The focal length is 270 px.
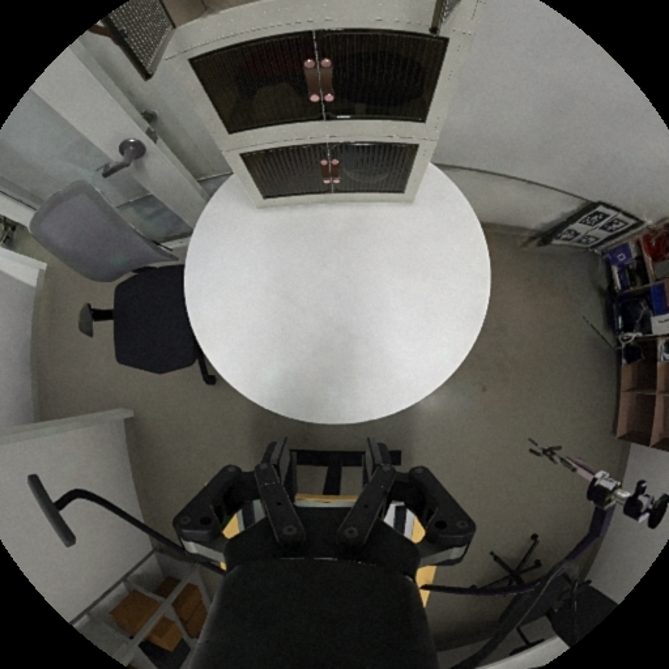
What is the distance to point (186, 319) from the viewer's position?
3.059ft

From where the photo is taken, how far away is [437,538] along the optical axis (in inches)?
3.41

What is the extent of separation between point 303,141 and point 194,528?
612 millimetres

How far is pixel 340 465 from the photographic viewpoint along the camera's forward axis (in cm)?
109.0

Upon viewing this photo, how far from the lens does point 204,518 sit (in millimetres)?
94

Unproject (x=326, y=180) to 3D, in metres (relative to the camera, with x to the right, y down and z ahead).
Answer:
(-0.021, -0.383, 0.601)

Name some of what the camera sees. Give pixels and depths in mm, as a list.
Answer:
- office chair [80,237]: 608 mm

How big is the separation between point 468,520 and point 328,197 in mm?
761

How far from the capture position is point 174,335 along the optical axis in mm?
930

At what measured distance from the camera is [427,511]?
0.114 meters

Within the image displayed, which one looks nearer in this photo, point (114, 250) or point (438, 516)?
point (438, 516)

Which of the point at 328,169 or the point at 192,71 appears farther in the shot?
the point at 328,169

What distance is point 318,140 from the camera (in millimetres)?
458

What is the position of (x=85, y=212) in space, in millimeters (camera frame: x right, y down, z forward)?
(-779, -382, 527)

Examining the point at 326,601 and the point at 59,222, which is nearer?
the point at 326,601

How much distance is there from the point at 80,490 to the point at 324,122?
3.070 ft

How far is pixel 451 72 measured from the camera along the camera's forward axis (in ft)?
0.846

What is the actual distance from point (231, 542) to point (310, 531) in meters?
0.035
